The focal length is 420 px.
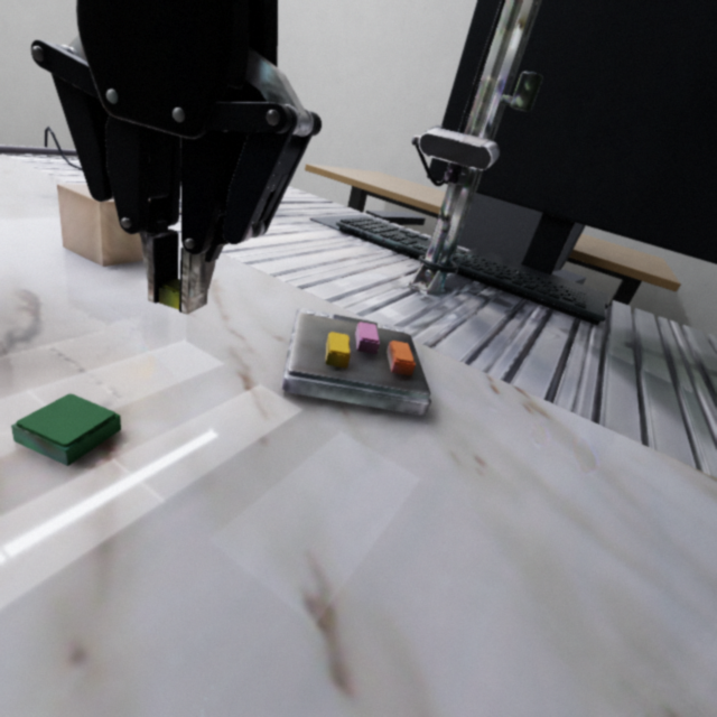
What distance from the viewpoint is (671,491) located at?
0.966ft

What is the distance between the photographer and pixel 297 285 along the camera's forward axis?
478 millimetres

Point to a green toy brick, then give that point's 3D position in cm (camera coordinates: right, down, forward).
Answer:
(76, 422), at (-13.7, 3.1, 20.6)

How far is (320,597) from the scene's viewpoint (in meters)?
0.171

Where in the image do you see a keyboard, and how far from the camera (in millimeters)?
(575, 300), 645 millimeters

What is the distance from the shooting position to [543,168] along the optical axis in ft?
2.485

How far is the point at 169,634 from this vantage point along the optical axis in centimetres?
14.8

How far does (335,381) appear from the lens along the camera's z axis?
11.22 inches

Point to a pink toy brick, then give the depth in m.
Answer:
[363, 337], 0.323 m

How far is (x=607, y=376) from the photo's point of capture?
1.490ft

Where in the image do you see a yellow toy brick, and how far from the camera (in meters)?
(334, 348), 0.296 meters

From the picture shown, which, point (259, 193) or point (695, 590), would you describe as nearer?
point (259, 193)

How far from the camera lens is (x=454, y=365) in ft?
1.274

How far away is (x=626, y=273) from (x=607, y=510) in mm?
1401

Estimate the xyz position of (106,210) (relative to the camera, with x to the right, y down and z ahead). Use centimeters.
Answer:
(-22.3, -13.2, 37.7)

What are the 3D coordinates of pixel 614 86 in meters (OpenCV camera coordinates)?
(0.407, -0.432, 0.675)

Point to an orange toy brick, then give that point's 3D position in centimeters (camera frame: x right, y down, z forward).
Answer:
[406, 362], at (3.5, 0.3, 30.8)

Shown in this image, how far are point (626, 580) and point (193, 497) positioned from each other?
220 millimetres

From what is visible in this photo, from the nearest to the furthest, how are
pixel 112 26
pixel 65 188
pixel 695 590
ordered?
pixel 112 26, pixel 695 590, pixel 65 188

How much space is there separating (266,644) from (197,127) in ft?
0.667

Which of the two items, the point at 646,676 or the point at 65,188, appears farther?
the point at 65,188

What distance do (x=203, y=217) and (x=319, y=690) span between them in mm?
198
